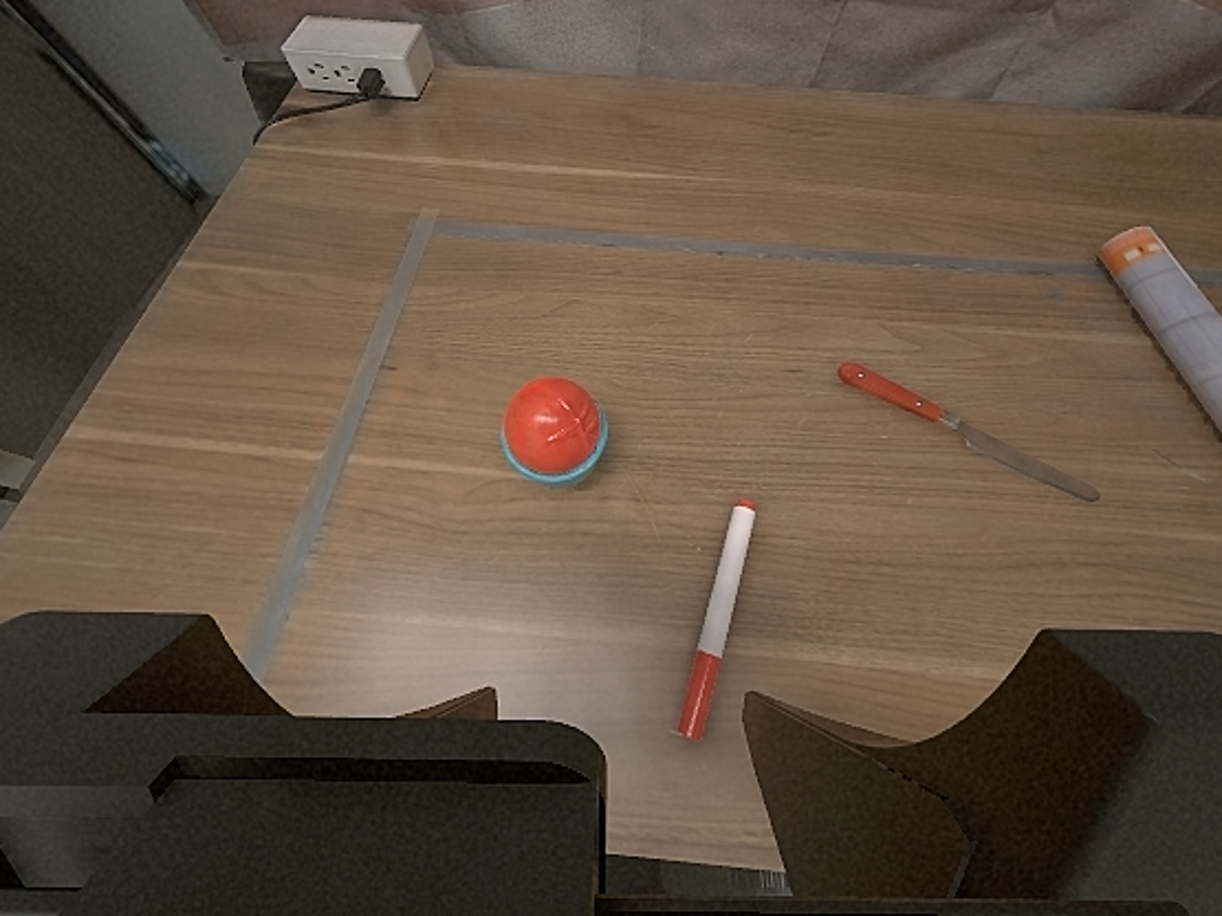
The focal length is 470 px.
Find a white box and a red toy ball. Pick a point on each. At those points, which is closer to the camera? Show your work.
White box: pixel (401, 56), depth ≈ 51.0 cm
Red toy ball: pixel (566, 434), depth ≈ 29.1 cm
Compare the depths: 29.1 < 51.0
Closer to the camera: red toy ball
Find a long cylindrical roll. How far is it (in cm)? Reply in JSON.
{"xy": [1174, 307], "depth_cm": 40.2}
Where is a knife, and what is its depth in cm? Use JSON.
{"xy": [1018, 463], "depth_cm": 36.9}
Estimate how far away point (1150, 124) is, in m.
0.557
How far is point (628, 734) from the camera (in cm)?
29.1
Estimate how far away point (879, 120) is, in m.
0.552
